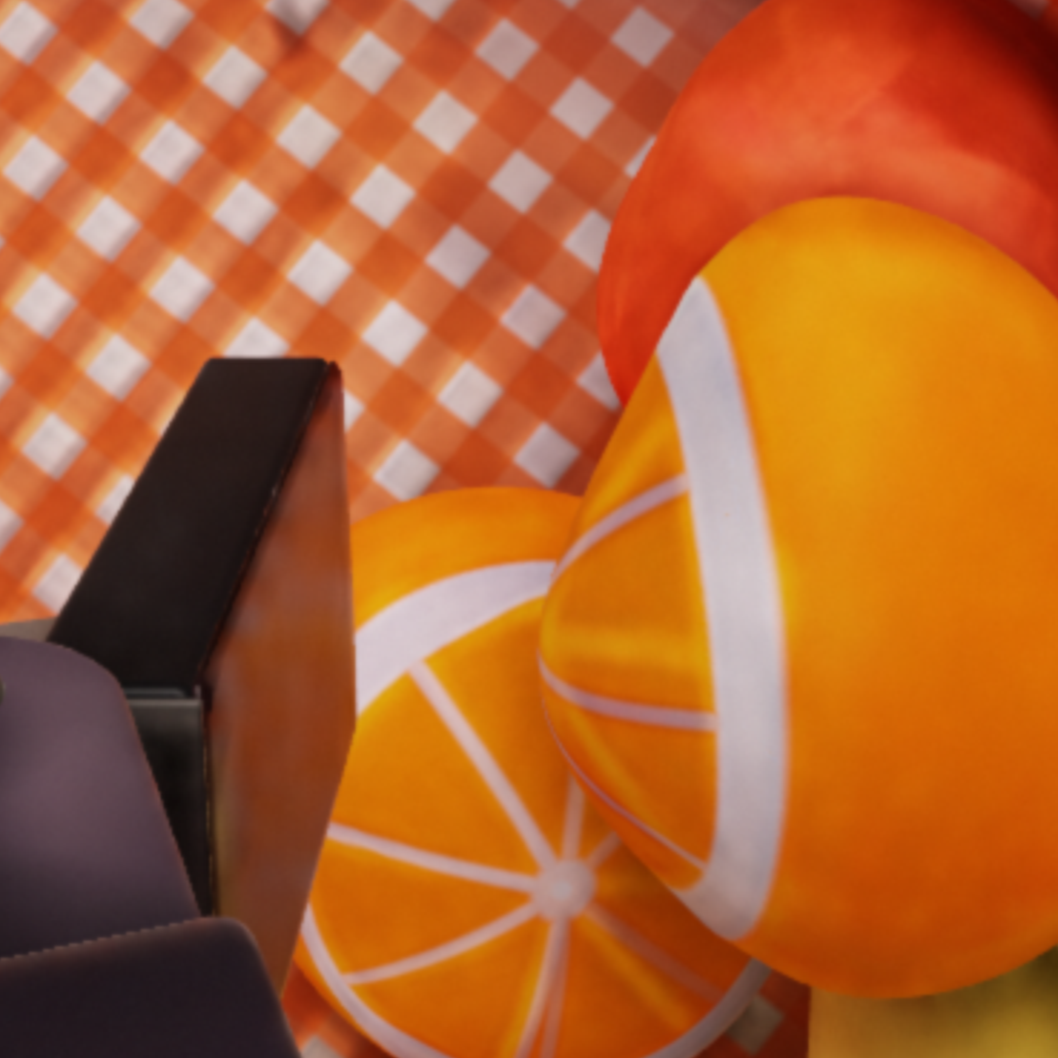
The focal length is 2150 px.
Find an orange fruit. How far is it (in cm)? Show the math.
Pixel: (861, 537)
Endpoints: (724, 940), (1049, 290)
Size in pixels = √((1049 − 724)² + (940 − 290)²) = 727 px
Physical size ≈ 5.1 cm
Depth = focal length × physical size / size in pixels = 2150 × 5.1 / 727 = 15.1 cm
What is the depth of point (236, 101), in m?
0.234
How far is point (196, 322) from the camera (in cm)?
23.1
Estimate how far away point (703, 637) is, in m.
0.143
